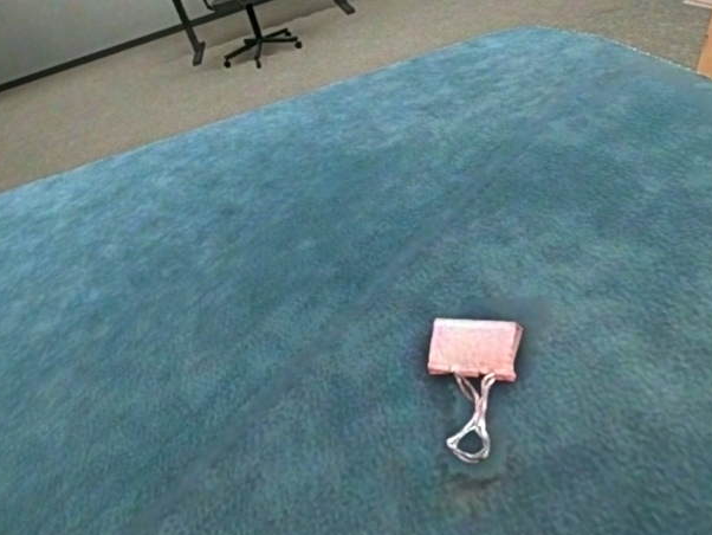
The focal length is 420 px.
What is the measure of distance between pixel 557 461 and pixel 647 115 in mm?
240

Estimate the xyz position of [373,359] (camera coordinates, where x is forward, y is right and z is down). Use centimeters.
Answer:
(20.9, 0.5, 3.9)

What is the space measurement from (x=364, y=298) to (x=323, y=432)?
7.0 cm

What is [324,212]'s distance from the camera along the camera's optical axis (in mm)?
290

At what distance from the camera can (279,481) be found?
0.181 m

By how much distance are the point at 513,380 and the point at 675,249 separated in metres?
0.106

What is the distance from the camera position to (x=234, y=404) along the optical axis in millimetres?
206

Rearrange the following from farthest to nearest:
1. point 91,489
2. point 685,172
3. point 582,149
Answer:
point 582,149 → point 685,172 → point 91,489

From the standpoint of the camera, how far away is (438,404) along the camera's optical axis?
19.0 cm

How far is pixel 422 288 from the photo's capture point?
23.1cm

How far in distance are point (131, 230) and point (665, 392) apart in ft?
1.103

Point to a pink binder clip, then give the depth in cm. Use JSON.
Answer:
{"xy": [479, 350], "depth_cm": 19.5}

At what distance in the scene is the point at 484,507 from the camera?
16.5cm

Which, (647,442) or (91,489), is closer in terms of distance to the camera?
(647,442)

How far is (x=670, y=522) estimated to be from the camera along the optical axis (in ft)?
0.509

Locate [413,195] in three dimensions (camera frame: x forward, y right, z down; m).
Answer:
(0.283, 0.035, -0.051)

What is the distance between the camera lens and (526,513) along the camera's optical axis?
16.2 cm
